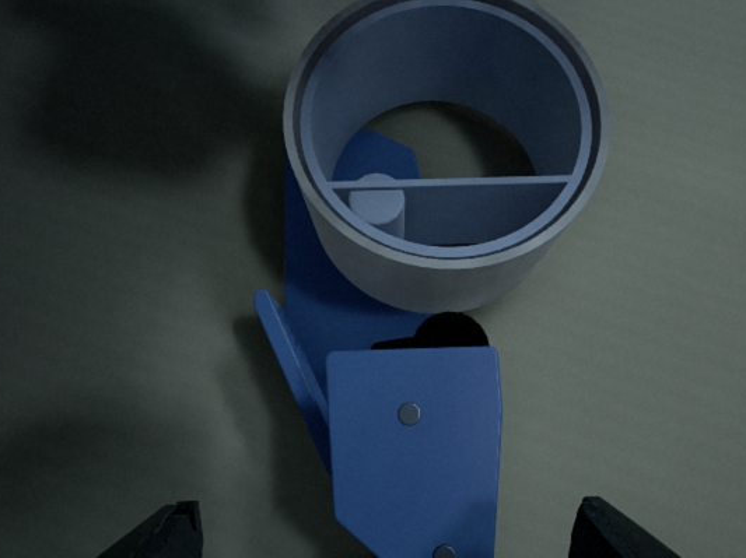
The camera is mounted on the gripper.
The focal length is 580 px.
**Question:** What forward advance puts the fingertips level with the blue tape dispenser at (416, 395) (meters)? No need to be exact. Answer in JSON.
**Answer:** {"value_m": 0.03}

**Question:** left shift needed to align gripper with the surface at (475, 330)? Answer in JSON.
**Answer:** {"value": false}

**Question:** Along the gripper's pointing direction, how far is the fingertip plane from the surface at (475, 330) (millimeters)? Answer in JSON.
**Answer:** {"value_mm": 46}

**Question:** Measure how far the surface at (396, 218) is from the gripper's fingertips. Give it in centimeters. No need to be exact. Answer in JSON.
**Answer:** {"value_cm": 7}

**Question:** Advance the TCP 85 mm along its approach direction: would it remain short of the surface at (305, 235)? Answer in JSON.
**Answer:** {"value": true}

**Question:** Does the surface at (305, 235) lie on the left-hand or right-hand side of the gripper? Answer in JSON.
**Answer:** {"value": "left"}

